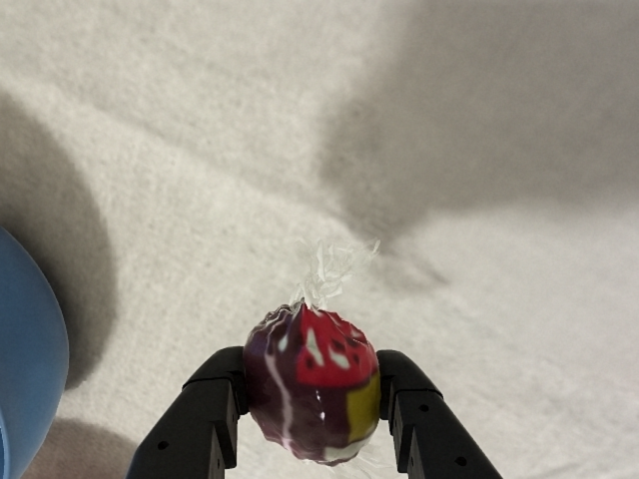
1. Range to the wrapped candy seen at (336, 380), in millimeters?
About 73 mm
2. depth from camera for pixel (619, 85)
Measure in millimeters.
About 99 mm
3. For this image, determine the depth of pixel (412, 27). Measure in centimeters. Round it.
About 11 cm
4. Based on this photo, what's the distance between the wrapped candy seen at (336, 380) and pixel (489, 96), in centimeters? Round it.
About 8 cm
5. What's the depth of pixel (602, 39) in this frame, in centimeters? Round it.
About 10 cm
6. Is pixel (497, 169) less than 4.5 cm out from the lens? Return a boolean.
False
